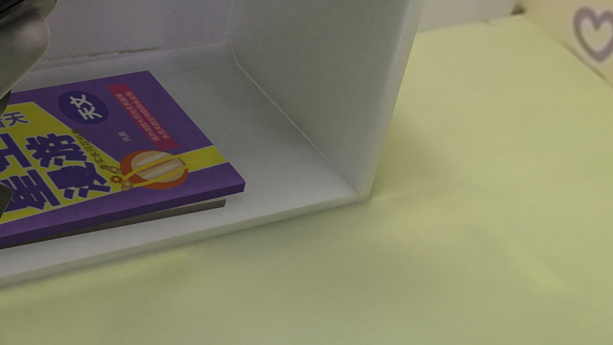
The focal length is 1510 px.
the spot at pixel <329, 160> depth from viewpoint: 1113mm
Euclidean distance the spot at pixel <161, 239> to the spot at pixel <170, 105>: 135mm
depth at the spot at pixel <137, 229>: 1005mm
viewer distance to the spot at pixel <336, 44>: 1078mm
the spot at pixel <170, 105> depth (from camera): 1099mm
